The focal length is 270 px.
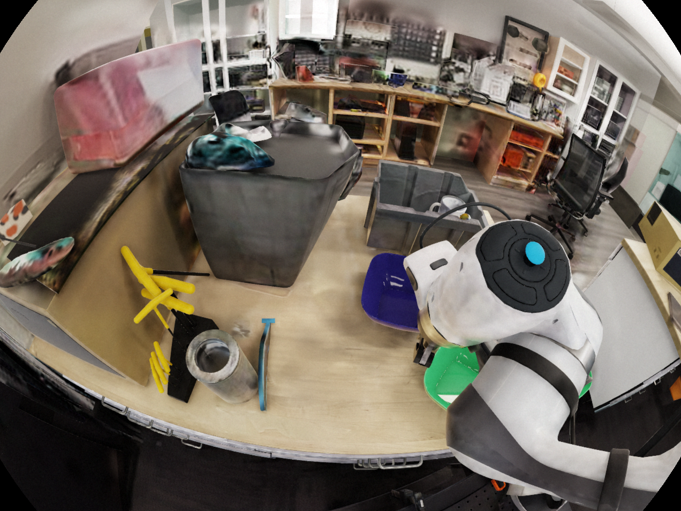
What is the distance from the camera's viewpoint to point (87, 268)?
0.311 metres

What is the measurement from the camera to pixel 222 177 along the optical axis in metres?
0.479

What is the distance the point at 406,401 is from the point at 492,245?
0.456m

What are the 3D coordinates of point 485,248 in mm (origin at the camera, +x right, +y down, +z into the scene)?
(95, -5, 161)

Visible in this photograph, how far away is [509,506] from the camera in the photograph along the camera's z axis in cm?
36.8

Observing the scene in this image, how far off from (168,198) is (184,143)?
0.498 ft

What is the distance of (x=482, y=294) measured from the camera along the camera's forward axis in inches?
6.14

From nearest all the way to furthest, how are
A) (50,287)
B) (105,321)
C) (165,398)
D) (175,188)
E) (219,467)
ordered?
1. (50,287)
2. (105,321)
3. (165,398)
4. (175,188)
5. (219,467)

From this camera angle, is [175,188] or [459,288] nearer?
[459,288]

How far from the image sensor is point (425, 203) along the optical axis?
0.873m

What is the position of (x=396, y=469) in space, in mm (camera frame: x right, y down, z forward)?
(273, 1039, 1022)

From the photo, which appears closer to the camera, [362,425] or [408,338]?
[362,425]

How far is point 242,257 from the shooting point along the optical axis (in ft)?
2.008

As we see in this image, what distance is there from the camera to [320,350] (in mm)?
570

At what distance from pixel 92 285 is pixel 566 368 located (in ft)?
2.012

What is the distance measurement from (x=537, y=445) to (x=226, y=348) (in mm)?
463

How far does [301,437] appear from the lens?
437 mm
